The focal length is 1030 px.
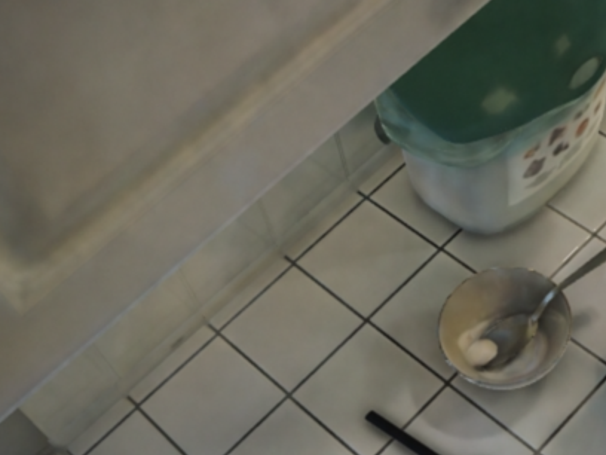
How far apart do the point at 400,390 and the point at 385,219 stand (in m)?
0.210

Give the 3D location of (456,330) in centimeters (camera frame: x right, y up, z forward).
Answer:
(14.8, -9.9, 97.7)

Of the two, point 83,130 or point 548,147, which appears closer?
point 83,130

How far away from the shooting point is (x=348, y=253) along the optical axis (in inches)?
43.27

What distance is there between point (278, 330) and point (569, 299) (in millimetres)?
297

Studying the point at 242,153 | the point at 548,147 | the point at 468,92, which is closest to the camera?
the point at 242,153

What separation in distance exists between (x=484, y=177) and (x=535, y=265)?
126 mm

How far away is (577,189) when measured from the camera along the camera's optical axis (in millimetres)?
1085

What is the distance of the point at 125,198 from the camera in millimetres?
475

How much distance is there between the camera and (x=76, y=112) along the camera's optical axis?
0.424 metres

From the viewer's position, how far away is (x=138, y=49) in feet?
1.408

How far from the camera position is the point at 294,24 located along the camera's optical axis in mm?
485

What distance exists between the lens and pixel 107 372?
3.383 feet

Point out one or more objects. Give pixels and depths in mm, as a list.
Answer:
- bowl [462,320]: 984 mm
- spoon [511,341]: 975 mm
- green bin liner [434,149]: 925 mm

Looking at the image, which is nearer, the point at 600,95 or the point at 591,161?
the point at 600,95

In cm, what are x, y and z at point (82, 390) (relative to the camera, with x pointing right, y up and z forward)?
(-21.8, -16.1, 101.8)

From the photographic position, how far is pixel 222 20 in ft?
1.483

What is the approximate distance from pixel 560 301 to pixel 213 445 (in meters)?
0.362
